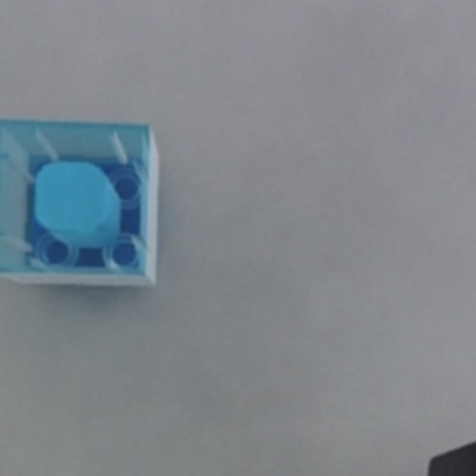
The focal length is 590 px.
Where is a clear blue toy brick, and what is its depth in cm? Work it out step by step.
Position in the image: (56, 177)
Endpoints: (72, 283), (76, 121)
Size in pixels = √((76 − 72)² + (283 − 121)²) = 162 px
Real size ≈ 3.4 cm
Distance = focal length × real size ÷ size in pixels = 590 × 3.4 ÷ 162 = 12.4 cm
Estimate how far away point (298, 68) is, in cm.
15.1
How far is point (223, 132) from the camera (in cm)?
14.9
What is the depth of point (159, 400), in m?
0.15
